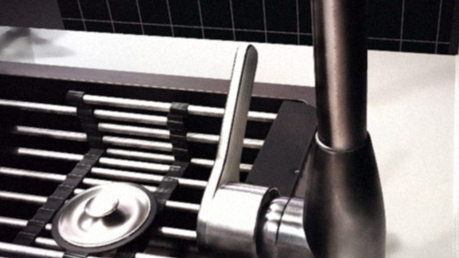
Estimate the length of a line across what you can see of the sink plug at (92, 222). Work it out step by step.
Real size ≈ 9.0 cm
Edge pixels: (51, 236), (157, 201)
Size in pixels = sqrt((157 - 51)^2 + (236 - 201)^2) = 112 px
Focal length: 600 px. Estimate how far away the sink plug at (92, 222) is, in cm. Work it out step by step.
Distance = focal length * real size / size in pixels = 600 * 9.0 / 112 = 48.2 cm
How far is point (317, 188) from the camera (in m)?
0.267
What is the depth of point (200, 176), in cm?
62.9
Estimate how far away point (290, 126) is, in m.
0.508
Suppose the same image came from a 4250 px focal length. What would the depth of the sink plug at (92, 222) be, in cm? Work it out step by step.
Distance = focal length * real size / size in pixels = 4250 * 9.0 / 112 = 341.5 cm
